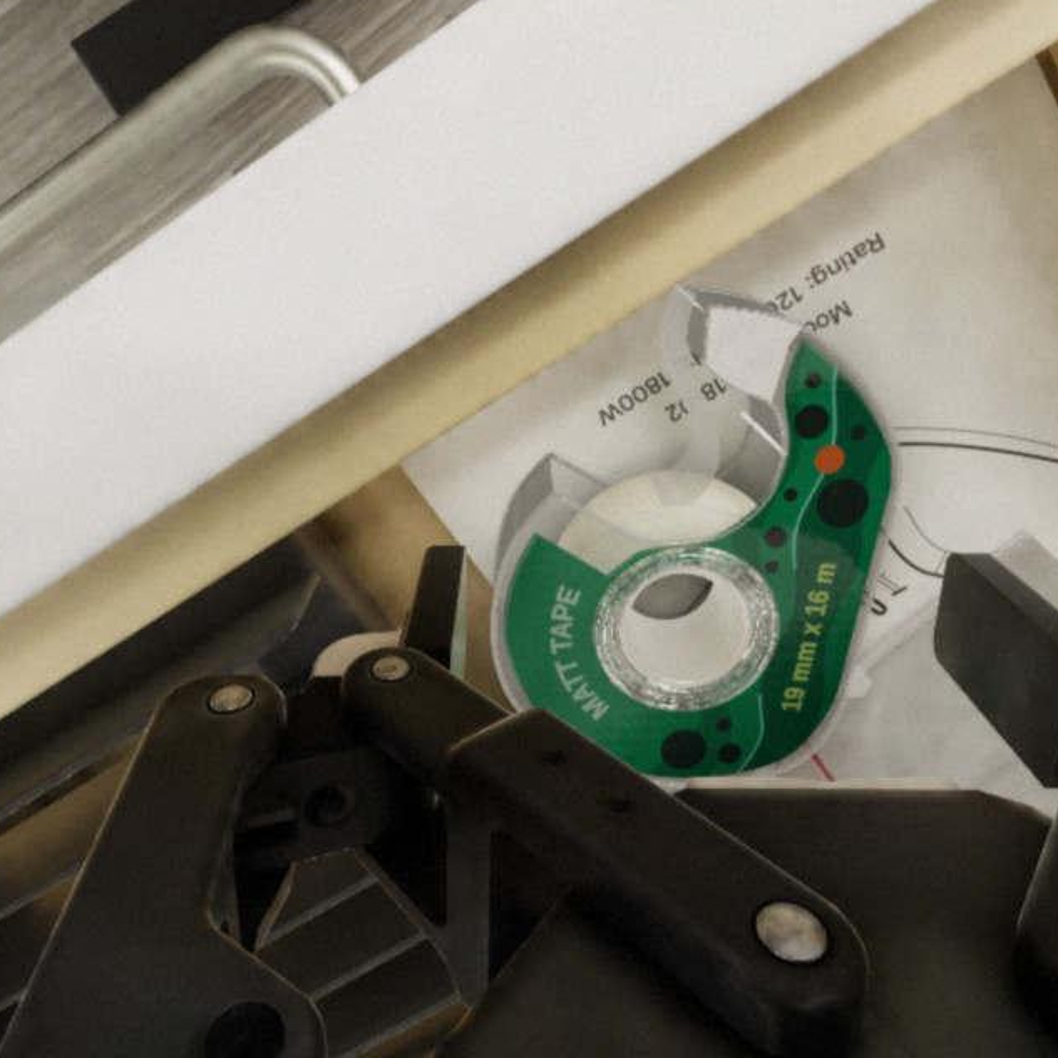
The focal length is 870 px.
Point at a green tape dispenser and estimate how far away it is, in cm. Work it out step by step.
Position in the image: (605, 543)
Edges: (544, 455), (866, 626)
Span in pixels = sqrt((866 - 544)^2 + (626 - 455)^2) = 365 px
Real span ≈ 7.2 cm
Depth = focal length * real span / span in pixels = 870 * 7.2 / 365 = 17.2 cm
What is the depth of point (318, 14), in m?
0.806
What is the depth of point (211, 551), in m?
0.099
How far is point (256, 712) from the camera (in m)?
0.100
